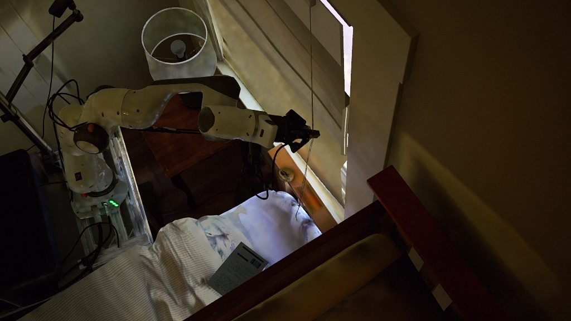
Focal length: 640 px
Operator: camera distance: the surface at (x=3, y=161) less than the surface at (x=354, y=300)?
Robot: No
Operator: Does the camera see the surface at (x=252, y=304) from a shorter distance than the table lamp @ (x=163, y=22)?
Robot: Yes
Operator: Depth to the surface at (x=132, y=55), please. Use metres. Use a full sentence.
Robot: In this image, the depth of the surface at (x=132, y=55) is roughly 3.14 meters.
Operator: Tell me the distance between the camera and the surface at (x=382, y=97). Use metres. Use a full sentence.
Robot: In camera coordinates, the surface at (x=382, y=97) has a depth of 1.31 meters.
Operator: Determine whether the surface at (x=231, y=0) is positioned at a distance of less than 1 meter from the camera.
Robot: No
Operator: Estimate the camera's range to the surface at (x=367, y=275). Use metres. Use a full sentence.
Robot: Measured from the camera, the surface at (x=367, y=275) is 1.35 meters away.
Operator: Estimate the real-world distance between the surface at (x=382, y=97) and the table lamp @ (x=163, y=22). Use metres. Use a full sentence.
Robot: The segment joining the surface at (x=382, y=97) and the table lamp @ (x=163, y=22) has a length of 1.51 meters.
